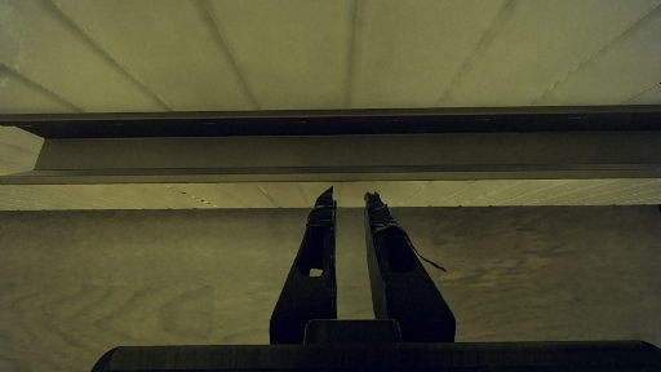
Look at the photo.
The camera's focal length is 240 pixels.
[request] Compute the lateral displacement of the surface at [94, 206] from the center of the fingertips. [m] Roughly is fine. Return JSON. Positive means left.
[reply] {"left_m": 0.22}
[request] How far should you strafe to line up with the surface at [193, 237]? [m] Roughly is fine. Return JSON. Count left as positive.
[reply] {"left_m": 0.21}
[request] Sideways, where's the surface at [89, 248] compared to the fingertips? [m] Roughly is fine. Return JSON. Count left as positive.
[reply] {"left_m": 0.36}
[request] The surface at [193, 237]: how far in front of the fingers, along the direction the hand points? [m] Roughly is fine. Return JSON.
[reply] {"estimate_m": 0.14}
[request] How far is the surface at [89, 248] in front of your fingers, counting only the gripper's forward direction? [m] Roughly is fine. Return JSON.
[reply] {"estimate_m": 0.13}
